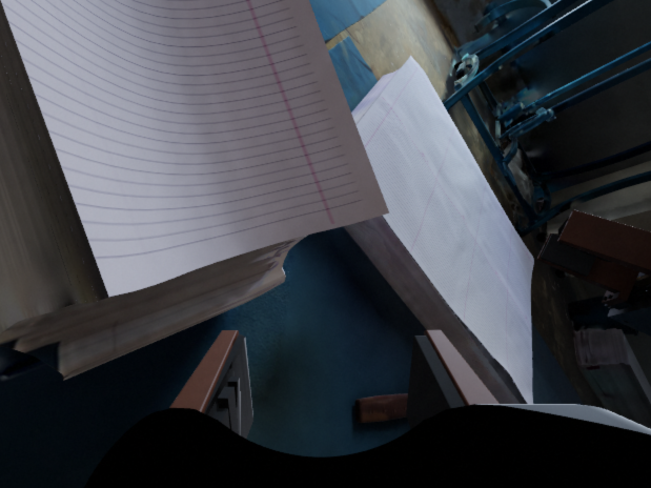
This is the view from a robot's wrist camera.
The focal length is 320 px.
Compute the depth of the spot at column 484, row 55 in camera coordinates.
A. 1.41 m
B. 0.64 m
C. 0.13 m
D. 0.29 m
A.
Compute the depth of the spot at column 309, row 67 in camera coordinates.
A. 1.94 m
B. 0.51 m
C. 0.26 m
D. 1.00 m
C.
Compute the depth of the spot at column 358, row 75 in camera coordinates.
A. 0.46 m
B. 0.87 m
C. 0.13 m
D. 0.25 m
B.
Compute the depth of the spot at column 74, row 25 in camera coordinates.
A. 0.38 m
B. 0.08 m
C. 0.17 m
D. 0.04 m
C.
Compute the depth of the spot at column 129, row 173 in camera coordinates.
A. 0.12 m
B. 0.25 m
C. 0.08 m
D. 0.18 m
D.
